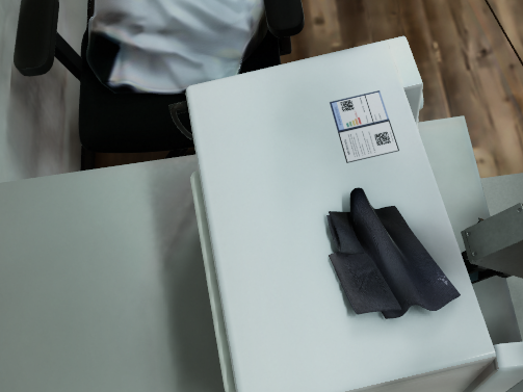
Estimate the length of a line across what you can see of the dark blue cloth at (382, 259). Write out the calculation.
Real size ≈ 10.1 cm
Opposite edges: (343, 289), (415, 236)
Size in pixels = √((415 - 343)² + (289 - 236)²) = 89 px
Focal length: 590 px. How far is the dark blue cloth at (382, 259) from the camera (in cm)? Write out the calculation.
Depth = focal length · real size / size in pixels = 590 · 10.1 / 89 = 67.0 cm
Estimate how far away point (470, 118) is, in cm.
189.2
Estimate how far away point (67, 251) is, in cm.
99.1
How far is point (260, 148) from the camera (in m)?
0.727
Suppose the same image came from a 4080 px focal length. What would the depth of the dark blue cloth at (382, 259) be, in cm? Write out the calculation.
Depth = focal length · real size / size in pixels = 4080 · 10.1 / 89 = 463.0 cm
